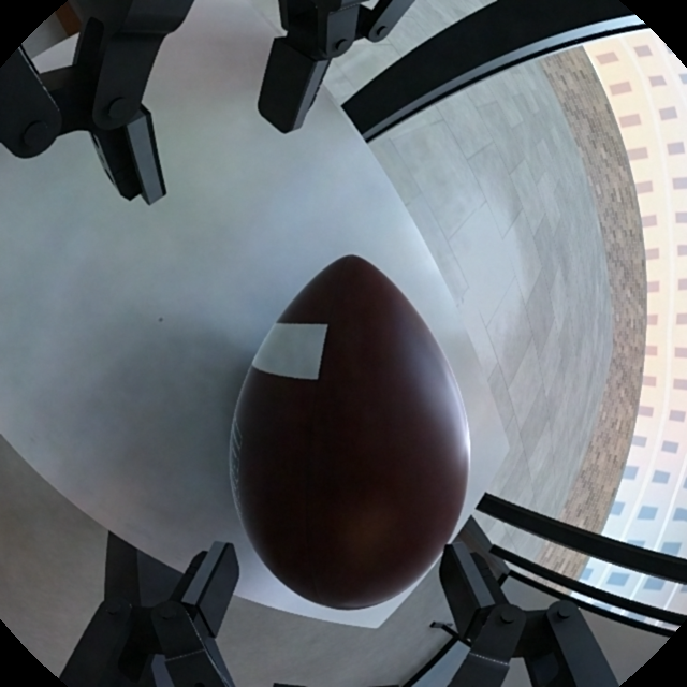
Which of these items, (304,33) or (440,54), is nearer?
(304,33)

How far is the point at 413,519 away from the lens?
0.113m

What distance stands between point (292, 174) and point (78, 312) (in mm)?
194

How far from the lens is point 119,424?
16.5 centimetres

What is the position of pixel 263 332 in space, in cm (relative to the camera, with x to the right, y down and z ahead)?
(-6.0, -0.8, 22.3)

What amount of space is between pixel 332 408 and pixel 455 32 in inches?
13.21

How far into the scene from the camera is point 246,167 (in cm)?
20.1

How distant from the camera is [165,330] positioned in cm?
18.2

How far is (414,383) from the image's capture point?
126 millimetres

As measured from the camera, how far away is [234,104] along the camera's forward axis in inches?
7.29

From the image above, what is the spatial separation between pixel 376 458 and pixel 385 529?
0.110 feet

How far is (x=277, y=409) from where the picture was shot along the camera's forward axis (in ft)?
0.407

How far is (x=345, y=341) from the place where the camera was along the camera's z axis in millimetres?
128

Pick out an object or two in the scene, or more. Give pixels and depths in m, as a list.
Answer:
- brown football [365,496]: 0.109 m

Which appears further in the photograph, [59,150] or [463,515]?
[463,515]

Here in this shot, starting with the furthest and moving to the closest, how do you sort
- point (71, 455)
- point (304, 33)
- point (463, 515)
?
point (463, 515)
point (71, 455)
point (304, 33)

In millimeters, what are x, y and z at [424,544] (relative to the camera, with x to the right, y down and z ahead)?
(38, 95, 118)

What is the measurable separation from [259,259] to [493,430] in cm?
43.2
